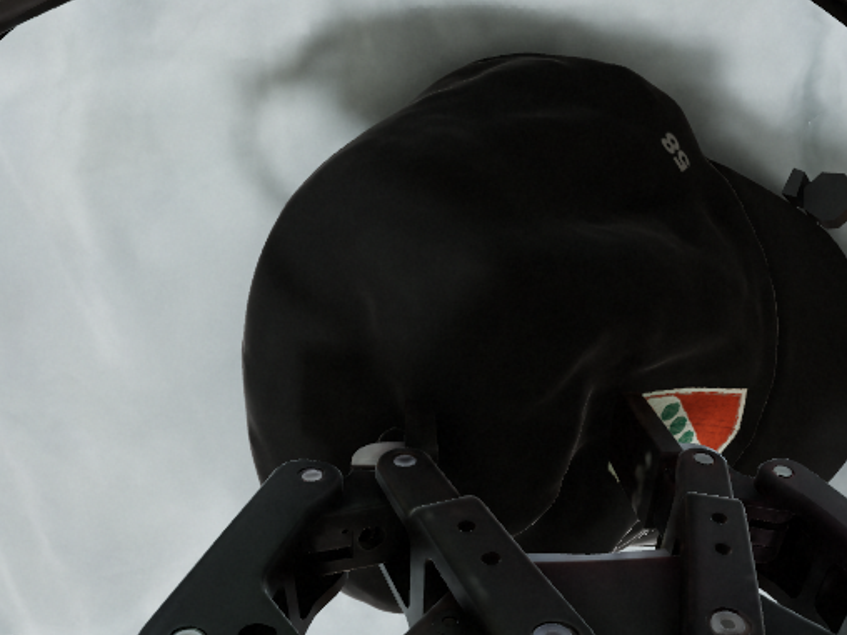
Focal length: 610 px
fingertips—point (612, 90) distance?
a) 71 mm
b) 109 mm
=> b) 109 mm
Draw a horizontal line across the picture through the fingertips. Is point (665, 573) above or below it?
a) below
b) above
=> a) below
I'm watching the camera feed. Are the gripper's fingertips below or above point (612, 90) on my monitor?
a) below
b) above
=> a) below
